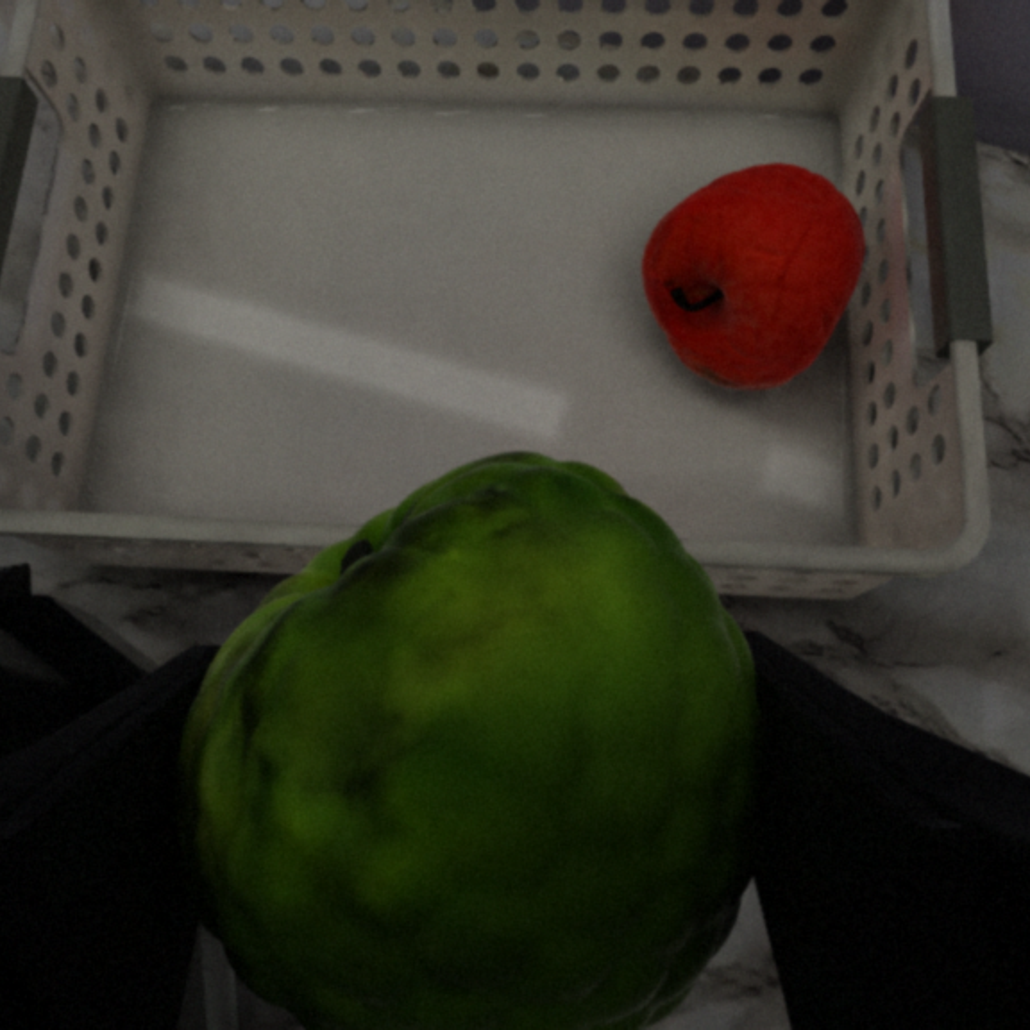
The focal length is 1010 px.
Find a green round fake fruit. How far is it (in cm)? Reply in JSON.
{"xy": [462, 827], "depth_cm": 9.7}
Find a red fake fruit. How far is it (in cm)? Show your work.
Position in the image: (739, 278)
Endpoints: (667, 338), (854, 207)
Size in pixels = √((854 - 667)² + (338 - 207)²) = 228 px
True size ≈ 7.0 cm
Depth = focal length × true size / size in pixels = 1010 × 7.0 / 228 = 31.0 cm
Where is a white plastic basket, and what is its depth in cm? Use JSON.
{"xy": [410, 227], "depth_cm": 38.3}
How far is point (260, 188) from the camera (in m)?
0.391
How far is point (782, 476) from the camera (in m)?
0.350
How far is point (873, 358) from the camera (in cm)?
33.6
